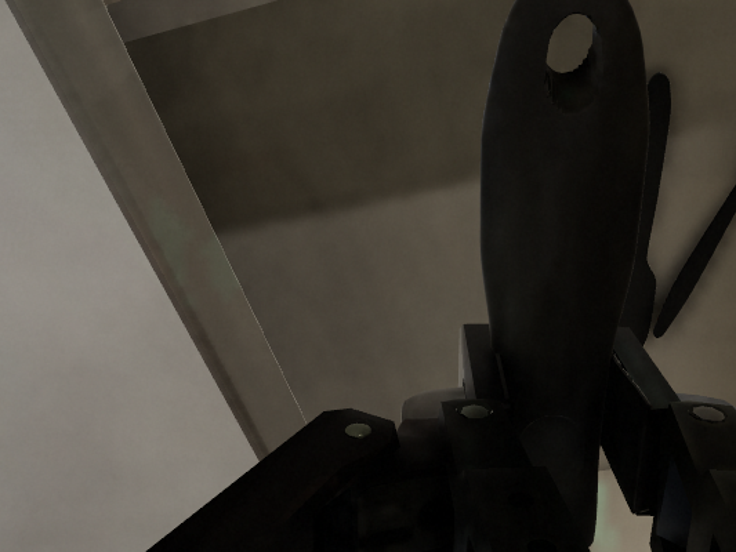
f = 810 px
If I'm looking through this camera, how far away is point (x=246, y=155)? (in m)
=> It's roughly 0.370 meters from the lens.
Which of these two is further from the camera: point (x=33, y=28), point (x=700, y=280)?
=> That's point (x=700, y=280).
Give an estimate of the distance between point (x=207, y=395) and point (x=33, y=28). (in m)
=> I'd say 0.110 meters.
